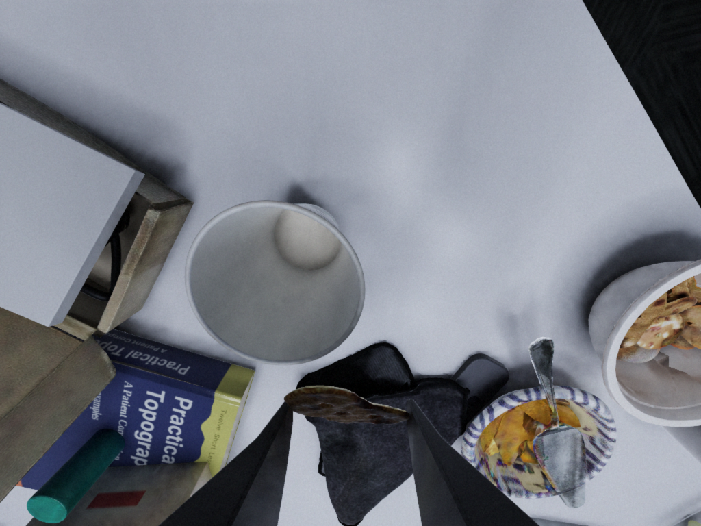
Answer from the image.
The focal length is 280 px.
Which has the lower depth value, the green cylinder block at [82, 463] or the serving spatula at [565, 457]? -> The green cylinder block.
Which has the lower depth value, point [678, 185] or point [80, 31]? -> Point [80, 31].
Which has the lower depth value, the white bowl at [651, 389] or point [683, 88]? -> The white bowl at [651, 389].
Checking: how far is point [452, 147] from my camera right now? -> 8.8 inches.
What's the length of the vector from the white bowl at [651, 389] to the green cylinder block at [82, 463]? -> 19.7 inches.
Along the viewing direction, how far away is point [435, 214]? -> 9.5 inches.
